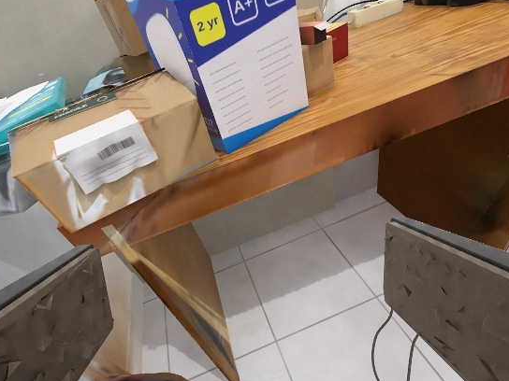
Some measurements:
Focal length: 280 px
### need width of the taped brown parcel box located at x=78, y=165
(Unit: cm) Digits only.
23.5

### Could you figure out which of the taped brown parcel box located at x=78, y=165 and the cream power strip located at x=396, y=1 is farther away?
cream power strip

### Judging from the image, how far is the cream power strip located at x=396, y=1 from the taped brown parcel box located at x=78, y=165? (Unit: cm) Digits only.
96.1

